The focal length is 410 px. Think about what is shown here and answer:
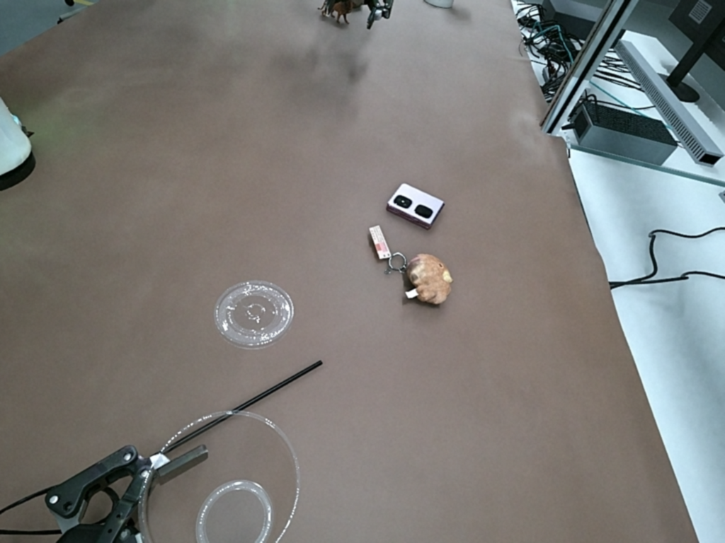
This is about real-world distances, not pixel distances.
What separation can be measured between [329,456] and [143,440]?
19.4 cm

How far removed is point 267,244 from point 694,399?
67.1 centimetres

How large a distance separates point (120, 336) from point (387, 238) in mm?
405

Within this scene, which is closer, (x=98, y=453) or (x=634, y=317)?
(x=98, y=453)

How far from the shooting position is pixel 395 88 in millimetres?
1029

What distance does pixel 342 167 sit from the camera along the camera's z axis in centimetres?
77.9

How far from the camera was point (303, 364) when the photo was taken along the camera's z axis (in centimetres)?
50.8

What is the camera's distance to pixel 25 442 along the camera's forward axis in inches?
15.81

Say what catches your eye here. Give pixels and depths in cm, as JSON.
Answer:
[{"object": "plush keychain", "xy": [423, 269], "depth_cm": 58.7}, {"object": "black straw", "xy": [268, 392], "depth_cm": 47.1}, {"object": "clear lid", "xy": [240, 331], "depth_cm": 51.1}]

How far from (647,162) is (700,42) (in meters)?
0.656

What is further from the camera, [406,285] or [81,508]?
[406,285]

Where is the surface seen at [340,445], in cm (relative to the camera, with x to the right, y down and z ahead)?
(-2.5, 19.3, 45.4)

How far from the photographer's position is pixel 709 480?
52.2cm

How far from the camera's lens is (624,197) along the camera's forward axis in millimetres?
921

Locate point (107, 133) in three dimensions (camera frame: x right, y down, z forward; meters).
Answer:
(-0.448, -0.242, 0.717)

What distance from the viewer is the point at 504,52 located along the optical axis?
1333 mm

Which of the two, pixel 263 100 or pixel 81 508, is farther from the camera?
pixel 263 100

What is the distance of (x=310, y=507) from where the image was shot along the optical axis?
41.1 cm
